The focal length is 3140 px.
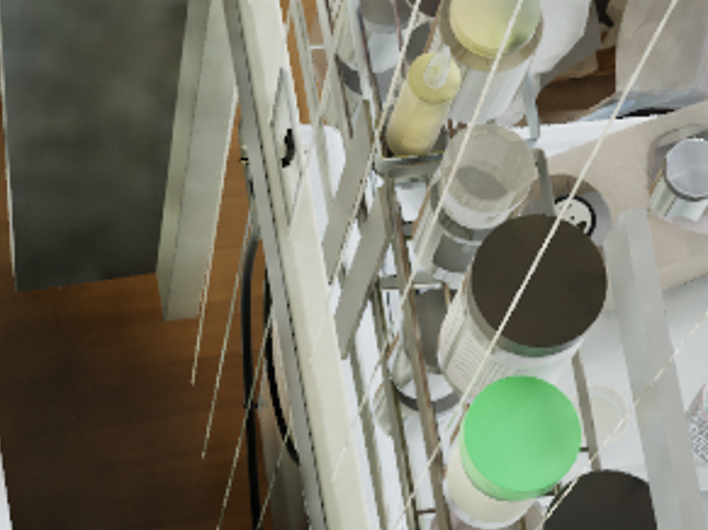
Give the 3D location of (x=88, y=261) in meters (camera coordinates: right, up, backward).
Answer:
(-0.270, 0.004, -3.205)

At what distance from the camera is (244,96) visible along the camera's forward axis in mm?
2164

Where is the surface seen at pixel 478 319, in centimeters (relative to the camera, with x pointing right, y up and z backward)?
(5.8, -2.6, -146.6)

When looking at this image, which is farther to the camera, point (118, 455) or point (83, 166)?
point (118, 455)

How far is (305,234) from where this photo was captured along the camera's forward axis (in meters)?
2.087

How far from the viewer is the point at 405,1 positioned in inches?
66.36

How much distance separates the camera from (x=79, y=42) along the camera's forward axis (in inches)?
98.89

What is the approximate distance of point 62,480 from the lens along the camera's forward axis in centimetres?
323.7

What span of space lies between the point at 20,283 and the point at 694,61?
90.8 cm

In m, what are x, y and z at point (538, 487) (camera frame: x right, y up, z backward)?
(0.086, -0.103, -1.456)

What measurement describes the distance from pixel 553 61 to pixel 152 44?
1.068ft

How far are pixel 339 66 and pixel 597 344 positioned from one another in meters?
0.615

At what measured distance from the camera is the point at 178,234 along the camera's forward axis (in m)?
2.944

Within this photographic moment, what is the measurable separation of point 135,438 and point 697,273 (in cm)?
105.8

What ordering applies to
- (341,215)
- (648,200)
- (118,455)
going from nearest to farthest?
(341,215) → (648,200) → (118,455)

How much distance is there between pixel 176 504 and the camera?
3241mm

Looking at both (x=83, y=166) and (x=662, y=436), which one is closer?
(x=662, y=436)

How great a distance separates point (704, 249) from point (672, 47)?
1.144ft

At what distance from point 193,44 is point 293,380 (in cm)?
45.1

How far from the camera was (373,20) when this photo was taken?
1.681m

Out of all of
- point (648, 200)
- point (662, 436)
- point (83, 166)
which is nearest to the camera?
point (662, 436)

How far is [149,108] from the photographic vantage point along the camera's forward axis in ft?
8.920

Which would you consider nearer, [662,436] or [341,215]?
[662,436]
